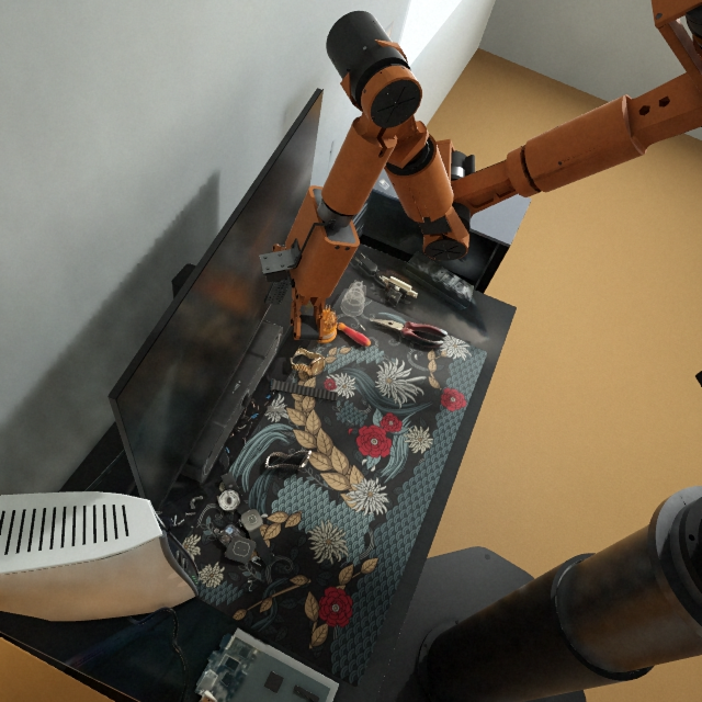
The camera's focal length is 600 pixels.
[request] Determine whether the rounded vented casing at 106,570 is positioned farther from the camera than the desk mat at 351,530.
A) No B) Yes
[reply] A) No
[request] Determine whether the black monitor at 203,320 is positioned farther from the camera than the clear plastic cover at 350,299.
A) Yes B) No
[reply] B) No
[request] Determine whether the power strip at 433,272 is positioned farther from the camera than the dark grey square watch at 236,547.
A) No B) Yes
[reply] B) Yes
